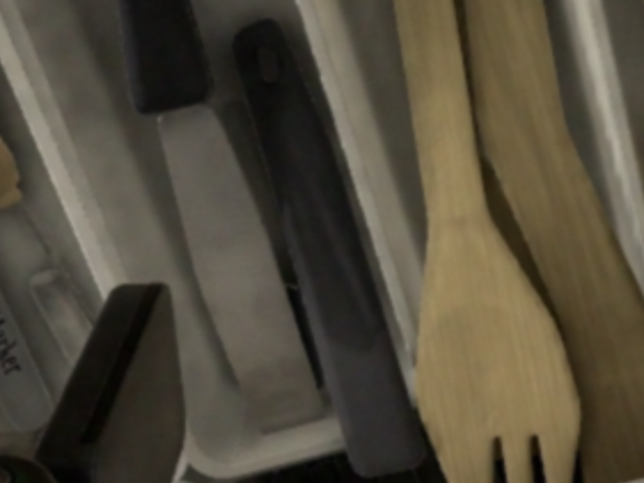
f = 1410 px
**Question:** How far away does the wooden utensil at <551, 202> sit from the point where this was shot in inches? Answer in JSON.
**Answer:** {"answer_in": 19.8}

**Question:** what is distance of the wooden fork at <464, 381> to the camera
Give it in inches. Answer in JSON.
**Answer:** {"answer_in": 20.4}

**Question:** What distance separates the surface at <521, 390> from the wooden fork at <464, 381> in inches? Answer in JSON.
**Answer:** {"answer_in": 0.8}

